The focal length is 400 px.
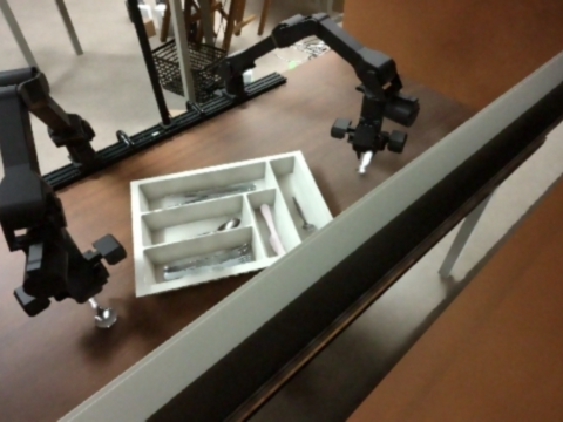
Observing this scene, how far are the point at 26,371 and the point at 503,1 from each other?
1.390 metres

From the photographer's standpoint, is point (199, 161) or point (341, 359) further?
point (341, 359)

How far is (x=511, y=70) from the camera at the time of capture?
1.138 meters

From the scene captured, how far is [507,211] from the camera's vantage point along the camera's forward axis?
1.981 meters

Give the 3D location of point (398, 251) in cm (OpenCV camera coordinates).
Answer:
(12.3, 4.3, 42.1)

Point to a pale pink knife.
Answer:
(277,244)

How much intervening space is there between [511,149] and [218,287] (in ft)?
1.933

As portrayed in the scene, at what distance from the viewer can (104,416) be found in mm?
315

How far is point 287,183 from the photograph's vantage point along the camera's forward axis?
1051 millimetres

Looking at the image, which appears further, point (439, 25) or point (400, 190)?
point (439, 25)

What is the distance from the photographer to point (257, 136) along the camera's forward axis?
3.895ft

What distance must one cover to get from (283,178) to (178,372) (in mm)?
763

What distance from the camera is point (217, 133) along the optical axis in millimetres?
1199

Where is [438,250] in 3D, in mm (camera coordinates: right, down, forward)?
(715, 179, 1822)

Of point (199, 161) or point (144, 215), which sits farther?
point (199, 161)

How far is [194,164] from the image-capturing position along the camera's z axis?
1.103 meters

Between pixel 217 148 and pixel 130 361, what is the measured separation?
621 millimetres

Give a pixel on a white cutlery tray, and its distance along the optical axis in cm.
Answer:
(293, 169), 106.9 cm

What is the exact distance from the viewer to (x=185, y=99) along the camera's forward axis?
2.590m
